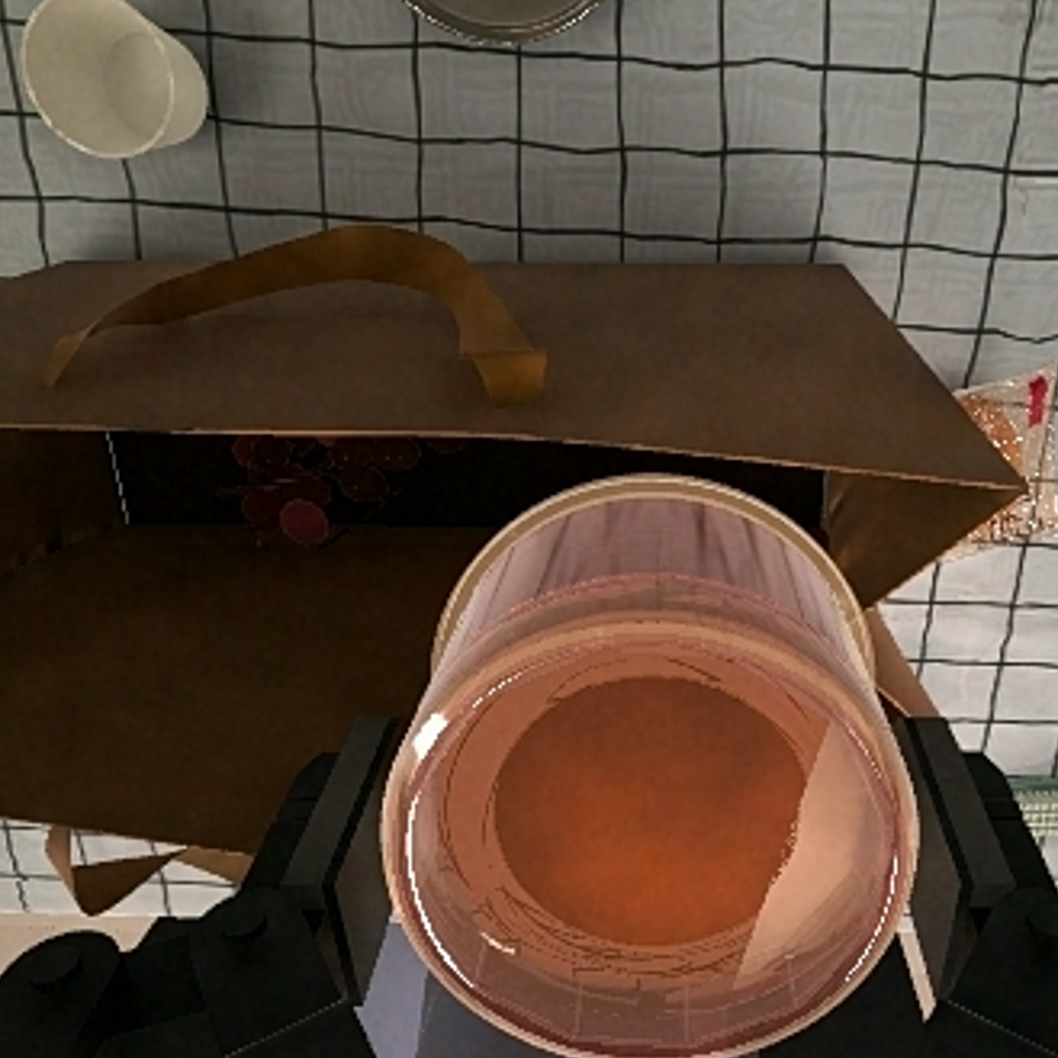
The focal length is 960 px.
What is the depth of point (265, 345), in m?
0.32
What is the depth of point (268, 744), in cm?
32.5
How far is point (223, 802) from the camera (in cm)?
29.7
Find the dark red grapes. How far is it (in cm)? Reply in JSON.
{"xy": [348, 458], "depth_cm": 45.7}
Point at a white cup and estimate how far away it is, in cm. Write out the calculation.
Location: (107, 82)
Opposite edges: (64, 138), (151, 22)
Apparent size = √((151 − 64)² + (138 − 22)²) = 145 px
Actual size ≈ 6.5 cm
Distance = focal length × actual size / apparent size = 960 × 6.5 / 145 = 43.0 cm
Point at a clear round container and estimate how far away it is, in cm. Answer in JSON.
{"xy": [644, 532], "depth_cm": 15.1}
